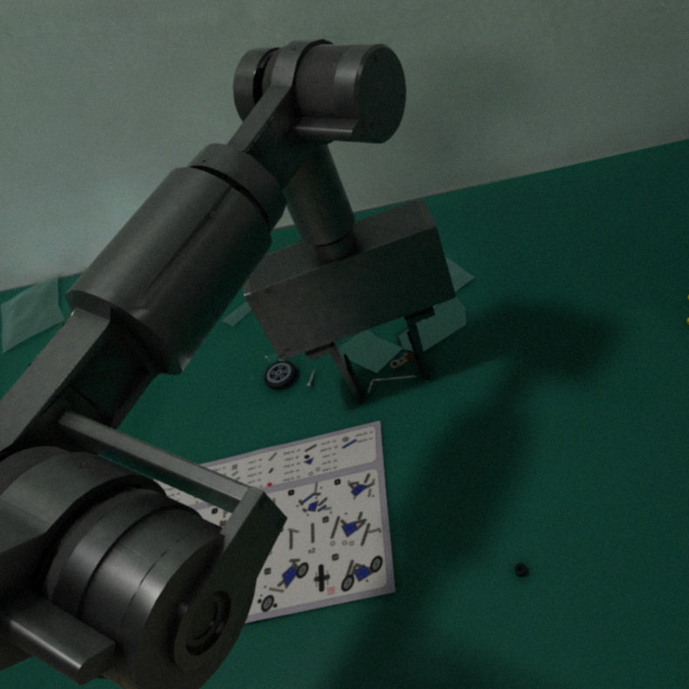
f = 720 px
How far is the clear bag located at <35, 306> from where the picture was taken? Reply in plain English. The clear bag located at <35, 306> is at a depth of 98.6cm.
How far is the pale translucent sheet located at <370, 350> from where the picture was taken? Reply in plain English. The pale translucent sheet located at <370, 350> is at a depth of 75.1cm.
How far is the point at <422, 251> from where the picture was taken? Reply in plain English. The point at <422, 251> is at a depth of 58.0cm.
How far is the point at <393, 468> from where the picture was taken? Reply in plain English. The point at <393, 468> is at a depth of 65.0cm.
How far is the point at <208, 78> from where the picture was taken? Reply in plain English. The point at <208, 78> is at a depth of 79.7cm.
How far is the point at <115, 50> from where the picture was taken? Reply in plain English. The point at <115, 50> is at a depth of 77.8cm.
